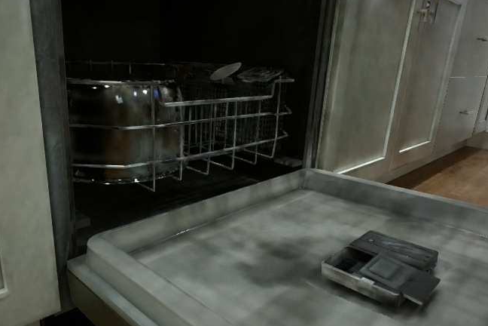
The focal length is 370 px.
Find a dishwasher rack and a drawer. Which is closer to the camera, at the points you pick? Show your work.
Dishwasher rack: at (190, 156), depth ≈ 60.0 cm
Drawer: at (455, 122), depth ≈ 158.1 cm
Compare the depths: 60.0 < 158.1
Closer to the camera: dishwasher rack
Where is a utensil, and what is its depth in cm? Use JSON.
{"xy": [227, 71], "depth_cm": 82.6}
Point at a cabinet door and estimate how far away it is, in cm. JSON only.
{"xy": [424, 121], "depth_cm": 131.1}
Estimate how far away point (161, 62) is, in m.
1.17
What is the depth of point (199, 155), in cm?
61.3
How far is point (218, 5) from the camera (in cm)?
96.0
